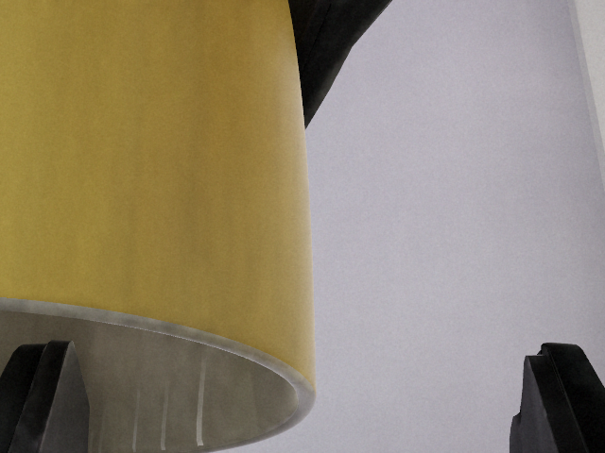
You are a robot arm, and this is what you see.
(1) quick check: the spot at pixel [4, 84] or the spot at pixel [550, 323] closer to cam?
Solution: the spot at pixel [4, 84]
(2) What's the as-the-crow-flies distance from the spot at pixel [554, 369] to the spot at pixel [4, 84]? In mm, please.
Solution: roughly 73 mm
(3) What's the distance from my viewpoint to the spot at pixel [120, 76]? In mm, please.
Solution: roughly 86 mm
(4) distance camera the spot at pixel [554, 369]
In mm, please.
Solution: roughly 99 mm
(5) What distance separates the spot at pixel [311, 159] from the camera? In mm, please.
Solution: roughly 663 mm
(6) Calculate the distance from the spot at pixel [508, 17] to the spot at pixel [120, 76]. In mm, please.
Solution: roughly 715 mm
